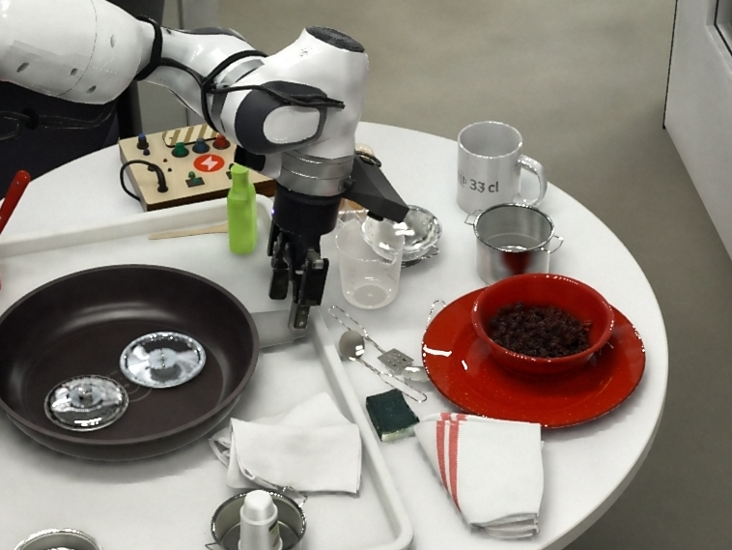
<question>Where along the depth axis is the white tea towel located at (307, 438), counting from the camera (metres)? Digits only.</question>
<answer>2.34</answer>
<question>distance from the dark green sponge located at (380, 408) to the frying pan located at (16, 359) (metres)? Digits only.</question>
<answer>0.43</answer>
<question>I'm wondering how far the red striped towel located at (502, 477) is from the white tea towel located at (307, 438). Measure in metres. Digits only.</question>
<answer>0.22</answer>
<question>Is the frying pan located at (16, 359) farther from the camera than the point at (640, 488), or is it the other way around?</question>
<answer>point at (640, 488)</answer>
